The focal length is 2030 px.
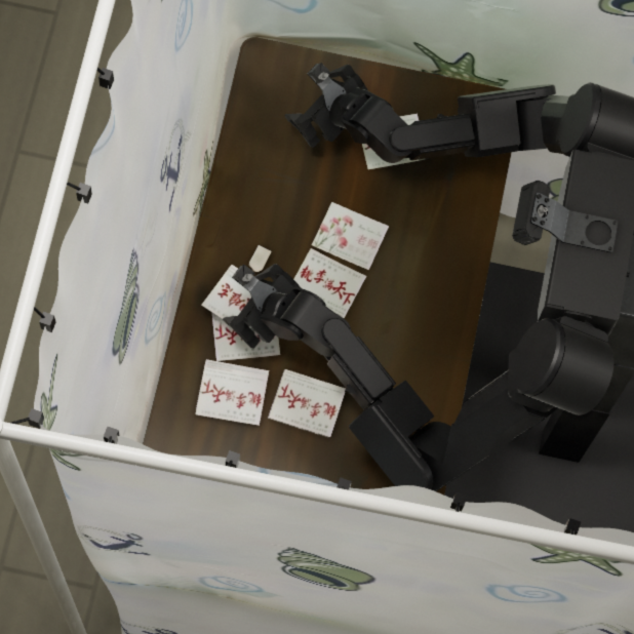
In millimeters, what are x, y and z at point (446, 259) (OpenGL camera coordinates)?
(229, 102, -3581)

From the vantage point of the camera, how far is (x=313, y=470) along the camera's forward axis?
11.315 ft

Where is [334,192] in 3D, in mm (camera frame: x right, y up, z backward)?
(32, 222, -3613)

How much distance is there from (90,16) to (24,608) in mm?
1331

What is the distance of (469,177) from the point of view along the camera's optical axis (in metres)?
3.632

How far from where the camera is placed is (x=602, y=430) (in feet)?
13.141

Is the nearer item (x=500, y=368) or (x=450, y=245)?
(x=450, y=245)

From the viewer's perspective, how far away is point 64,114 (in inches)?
174.98

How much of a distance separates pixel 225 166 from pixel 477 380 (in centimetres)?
74.4

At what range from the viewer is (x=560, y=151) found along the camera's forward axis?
3341 millimetres

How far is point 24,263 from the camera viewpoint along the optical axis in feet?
14.209

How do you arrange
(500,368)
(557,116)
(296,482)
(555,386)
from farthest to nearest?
(500,368) > (557,116) > (555,386) > (296,482)

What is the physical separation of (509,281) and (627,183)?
101.5 cm

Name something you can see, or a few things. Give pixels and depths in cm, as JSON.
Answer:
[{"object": "white greeting card", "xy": [308, 409], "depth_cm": 347.7}]

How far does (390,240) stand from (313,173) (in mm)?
185

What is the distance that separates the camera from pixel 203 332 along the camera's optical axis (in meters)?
3.519

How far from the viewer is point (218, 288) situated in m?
3.506

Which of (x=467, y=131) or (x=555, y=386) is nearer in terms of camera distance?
(x=555, y=386)
